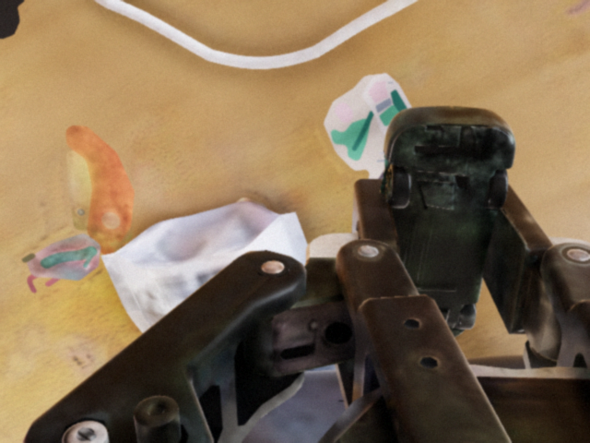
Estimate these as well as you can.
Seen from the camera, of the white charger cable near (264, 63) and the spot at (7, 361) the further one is the spot at (7, 361).
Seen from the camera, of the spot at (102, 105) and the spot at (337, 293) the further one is the spot at (102, 105).
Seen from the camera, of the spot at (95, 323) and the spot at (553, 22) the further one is the spot at (95, 323).
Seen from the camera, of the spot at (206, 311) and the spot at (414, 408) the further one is the spot at (206, 311).
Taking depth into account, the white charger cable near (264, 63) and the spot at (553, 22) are 0.097m apart.
